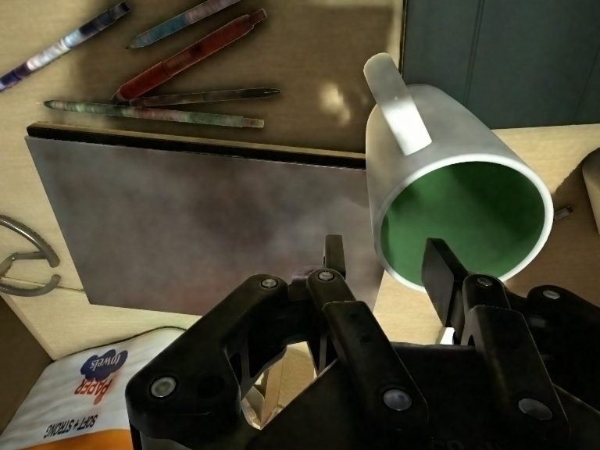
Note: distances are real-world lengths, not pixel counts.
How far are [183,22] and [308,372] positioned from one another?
1.423ft

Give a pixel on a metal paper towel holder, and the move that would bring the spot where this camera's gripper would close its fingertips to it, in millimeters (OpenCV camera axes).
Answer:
[49,254], offset (-331, 22, 276)

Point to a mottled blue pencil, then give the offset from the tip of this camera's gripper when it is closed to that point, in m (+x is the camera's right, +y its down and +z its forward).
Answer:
[153,37], offset (-0.149, -0.157, 0.121)

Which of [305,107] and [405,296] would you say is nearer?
[305,107]

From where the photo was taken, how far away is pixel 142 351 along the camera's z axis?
1.641 ft

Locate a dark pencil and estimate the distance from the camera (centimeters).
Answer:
(253, 93), 31.4 centimeters

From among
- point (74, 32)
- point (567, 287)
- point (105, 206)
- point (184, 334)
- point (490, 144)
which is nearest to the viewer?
point (184, 334)

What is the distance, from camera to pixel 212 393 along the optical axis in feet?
0.277

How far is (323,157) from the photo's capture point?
1.101 feet

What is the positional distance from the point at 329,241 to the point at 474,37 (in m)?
0.214

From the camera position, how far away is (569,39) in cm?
26.9

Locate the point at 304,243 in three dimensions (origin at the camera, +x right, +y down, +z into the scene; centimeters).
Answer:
(0.4, 1.9, 38.8)

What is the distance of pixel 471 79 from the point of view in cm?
29.0

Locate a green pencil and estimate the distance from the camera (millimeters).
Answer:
[166,116], 331 millimeters

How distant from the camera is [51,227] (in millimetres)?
433

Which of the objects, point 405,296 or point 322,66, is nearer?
point 322,66

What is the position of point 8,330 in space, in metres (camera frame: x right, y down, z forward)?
(-0.591, 0.215, 0.775)

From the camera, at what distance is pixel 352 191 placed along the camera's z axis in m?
0.347

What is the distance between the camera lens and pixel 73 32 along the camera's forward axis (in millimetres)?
296

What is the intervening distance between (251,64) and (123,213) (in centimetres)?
19.6

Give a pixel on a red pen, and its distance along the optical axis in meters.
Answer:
(226, 32), 0.284 meters

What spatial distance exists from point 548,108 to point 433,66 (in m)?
0.100
